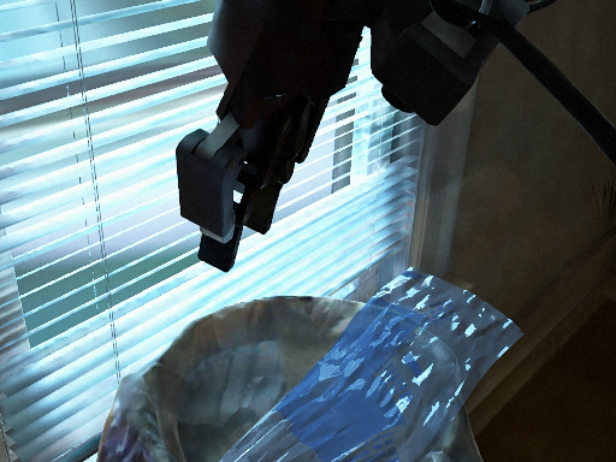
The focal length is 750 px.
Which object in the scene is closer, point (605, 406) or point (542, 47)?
point (542, 47)

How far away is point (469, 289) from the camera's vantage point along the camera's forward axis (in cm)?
116.9

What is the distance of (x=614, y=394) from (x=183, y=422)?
56.22 inches

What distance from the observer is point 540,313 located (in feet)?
5.803

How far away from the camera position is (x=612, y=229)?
6.754ft

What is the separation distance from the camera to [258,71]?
351mm

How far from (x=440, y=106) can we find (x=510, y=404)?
1.498 metres

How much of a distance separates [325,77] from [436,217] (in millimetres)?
756

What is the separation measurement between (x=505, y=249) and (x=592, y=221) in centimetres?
57.6

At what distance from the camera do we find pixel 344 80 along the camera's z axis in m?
0.372

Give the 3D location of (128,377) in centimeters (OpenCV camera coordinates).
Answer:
(-12.8, 10.4, 53.3)

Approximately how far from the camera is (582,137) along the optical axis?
1492 millimetres

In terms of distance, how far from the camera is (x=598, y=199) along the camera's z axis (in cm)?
174.6

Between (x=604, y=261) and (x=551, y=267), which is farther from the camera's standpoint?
(x=604, y=261)

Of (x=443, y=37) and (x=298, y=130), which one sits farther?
(x=298, y=130)

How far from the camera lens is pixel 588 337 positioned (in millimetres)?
1889

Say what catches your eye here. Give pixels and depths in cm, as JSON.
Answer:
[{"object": "plastic packaging", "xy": [378, 408], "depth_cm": 49.4}]

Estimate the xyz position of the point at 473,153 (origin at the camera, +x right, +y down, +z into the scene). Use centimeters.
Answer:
(25.1, -11.8, 114.1)
